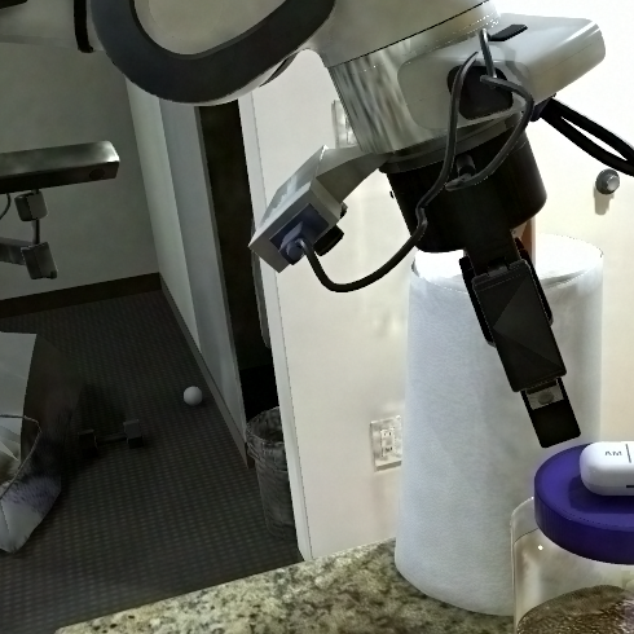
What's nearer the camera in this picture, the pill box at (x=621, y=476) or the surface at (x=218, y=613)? pill box at (x=621, y=476)
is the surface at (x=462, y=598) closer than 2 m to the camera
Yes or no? yes
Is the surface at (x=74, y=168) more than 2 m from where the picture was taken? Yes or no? no
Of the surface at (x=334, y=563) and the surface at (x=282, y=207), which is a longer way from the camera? surface at (x=334, y=563)
